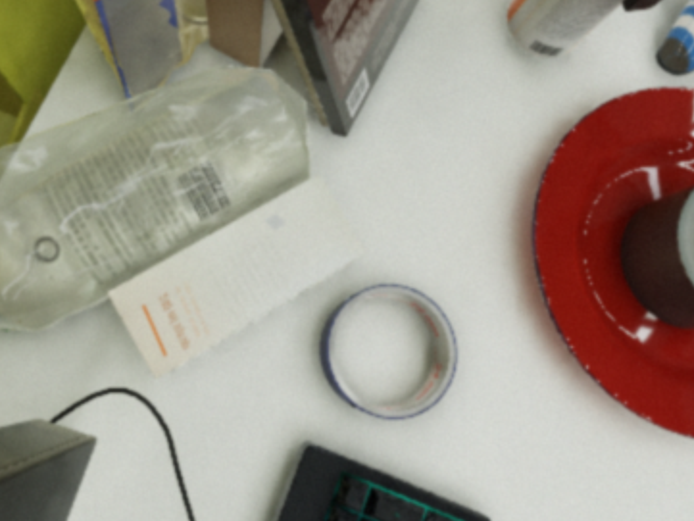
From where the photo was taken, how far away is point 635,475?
1.154ft

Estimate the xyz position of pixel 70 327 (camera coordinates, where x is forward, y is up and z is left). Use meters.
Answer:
(0.269, -0.047, 0.189)

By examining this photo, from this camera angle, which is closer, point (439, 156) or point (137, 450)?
point (137, 450)

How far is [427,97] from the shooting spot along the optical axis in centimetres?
37.6

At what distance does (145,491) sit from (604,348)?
12.79 inches

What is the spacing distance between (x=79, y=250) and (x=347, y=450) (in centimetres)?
21.0

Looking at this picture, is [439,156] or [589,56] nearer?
[439,156]

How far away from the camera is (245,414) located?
288mm

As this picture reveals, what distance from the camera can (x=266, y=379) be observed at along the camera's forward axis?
0.30 meters

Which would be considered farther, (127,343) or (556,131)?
(556,131)

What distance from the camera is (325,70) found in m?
0.29

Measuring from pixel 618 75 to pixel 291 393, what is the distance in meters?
0.37

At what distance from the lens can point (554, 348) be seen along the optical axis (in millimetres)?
357

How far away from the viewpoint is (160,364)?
0.751 ft

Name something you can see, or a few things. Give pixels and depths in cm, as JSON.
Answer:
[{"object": "white box", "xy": [285, 247], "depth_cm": 26.0}]

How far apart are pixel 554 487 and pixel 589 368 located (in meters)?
0.09

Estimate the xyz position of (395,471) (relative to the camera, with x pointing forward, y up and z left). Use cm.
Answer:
(30.7, -14.6, -2.4)

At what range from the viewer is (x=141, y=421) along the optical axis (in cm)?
26.9
